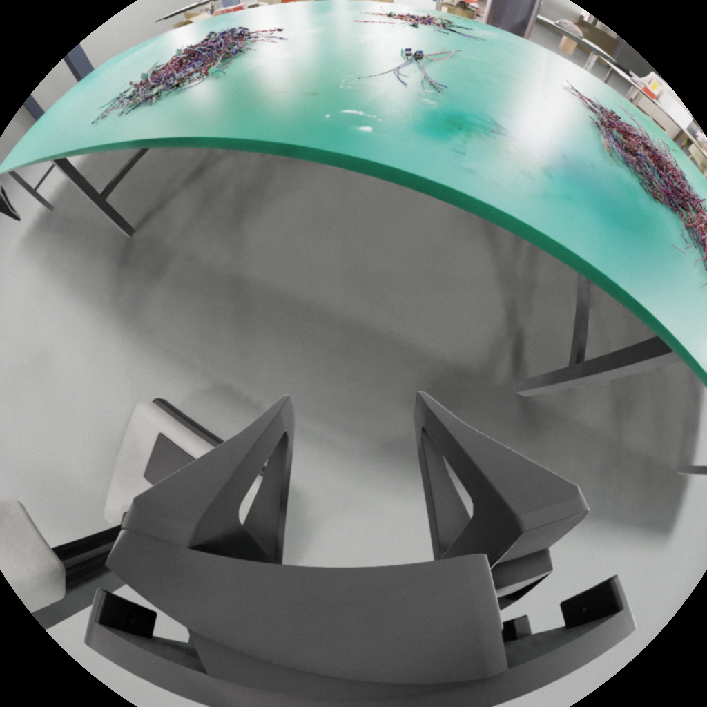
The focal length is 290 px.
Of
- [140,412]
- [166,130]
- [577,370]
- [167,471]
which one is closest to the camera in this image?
[166,130]

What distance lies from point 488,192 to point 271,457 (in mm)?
260

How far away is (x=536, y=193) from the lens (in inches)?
8.24

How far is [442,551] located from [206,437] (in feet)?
2.59

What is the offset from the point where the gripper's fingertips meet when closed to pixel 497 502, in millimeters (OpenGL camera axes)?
(29, -8, 70)

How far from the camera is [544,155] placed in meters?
0.23

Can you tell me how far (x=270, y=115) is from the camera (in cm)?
23.7

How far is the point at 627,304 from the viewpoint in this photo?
0.20 meters

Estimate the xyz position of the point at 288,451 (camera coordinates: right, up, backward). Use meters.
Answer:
(-0.025, -0.037, -0.103)

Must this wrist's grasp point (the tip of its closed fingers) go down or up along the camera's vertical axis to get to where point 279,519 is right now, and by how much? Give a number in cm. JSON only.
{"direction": "down", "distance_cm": 3.7}

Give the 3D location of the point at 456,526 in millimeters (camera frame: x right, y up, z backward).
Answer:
(36, -60, -82)

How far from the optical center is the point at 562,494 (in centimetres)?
4.1

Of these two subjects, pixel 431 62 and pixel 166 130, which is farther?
pixel 431 62

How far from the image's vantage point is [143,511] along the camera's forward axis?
39 mm

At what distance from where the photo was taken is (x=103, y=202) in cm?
76.1

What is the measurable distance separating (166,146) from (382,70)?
0.32 meters

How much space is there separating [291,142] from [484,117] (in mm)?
238

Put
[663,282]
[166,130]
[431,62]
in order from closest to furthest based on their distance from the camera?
[663,282], [166,130], [431,62]

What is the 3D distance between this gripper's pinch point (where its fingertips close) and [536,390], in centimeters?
83.2

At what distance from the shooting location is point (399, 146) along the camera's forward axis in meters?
0.22

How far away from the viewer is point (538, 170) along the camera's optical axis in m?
0.22

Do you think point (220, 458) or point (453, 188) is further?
point (453, 188)

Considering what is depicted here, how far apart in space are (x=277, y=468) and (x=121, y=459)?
0.86 meters

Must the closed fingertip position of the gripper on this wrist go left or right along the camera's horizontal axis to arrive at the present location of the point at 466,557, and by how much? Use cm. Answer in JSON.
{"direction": "right", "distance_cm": 1.8}

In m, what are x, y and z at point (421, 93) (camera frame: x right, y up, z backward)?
(0.087, 0.331, -0.250)

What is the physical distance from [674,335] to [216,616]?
1.391ft

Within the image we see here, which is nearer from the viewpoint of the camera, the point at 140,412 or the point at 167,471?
the point at 167,471
